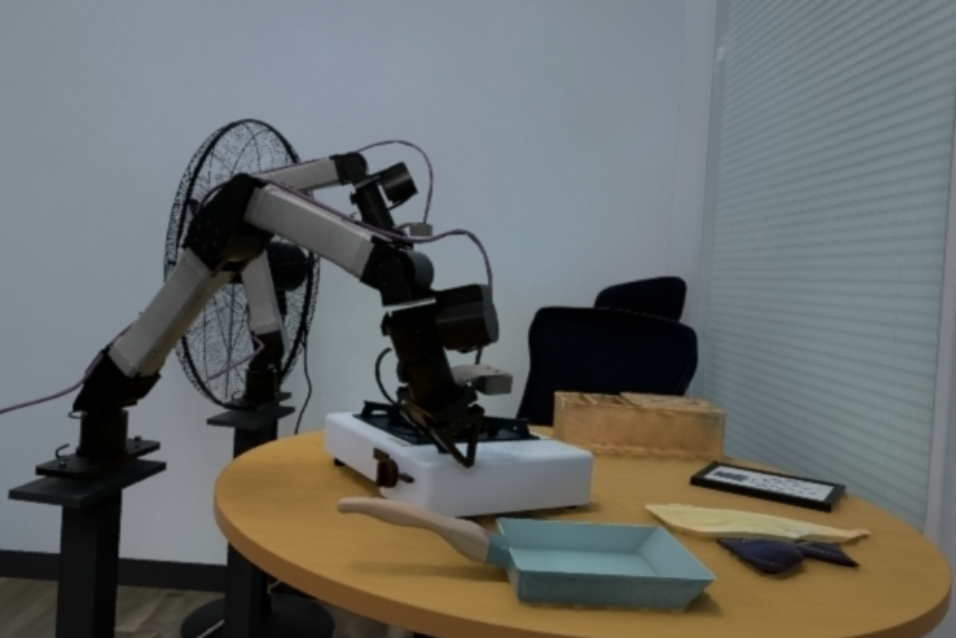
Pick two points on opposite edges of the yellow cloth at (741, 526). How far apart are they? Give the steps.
Real size ≈ 24.7 cm
Edges: (656, 517), (852, 538)
Size in the image = sqrt((852 - 656)^2 + (538 - 517)^2) = 197 px
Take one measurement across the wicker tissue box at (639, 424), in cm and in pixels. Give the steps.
Real size ≈ 31.2 cm
Edges: (554, 419), (724, 430)
Size in the image = sqrt((724 - 554)^2 + (430 - 419)^2) = 170 px
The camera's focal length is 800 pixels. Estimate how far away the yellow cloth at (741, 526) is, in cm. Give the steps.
Distance = focal length * real size / size in the image = 800 * 24.7 / 197 = 100.3 cm
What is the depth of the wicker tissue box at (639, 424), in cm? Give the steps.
Distance = focal length * real size / size in the image = 800 * 31.2 / 170 = 146.8 cm
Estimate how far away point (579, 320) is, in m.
2.38
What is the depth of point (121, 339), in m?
1.07
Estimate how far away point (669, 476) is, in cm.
134.3
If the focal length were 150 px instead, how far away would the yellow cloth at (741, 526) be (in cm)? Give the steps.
Distance = focal length * real size / size in the image = 150 * 24.7 / 197 = 18.8 cm
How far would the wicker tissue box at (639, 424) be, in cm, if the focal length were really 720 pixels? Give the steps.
Distance = focal length * real size / size in the image = 720 * 31.2 / 170 = 132.1 cm
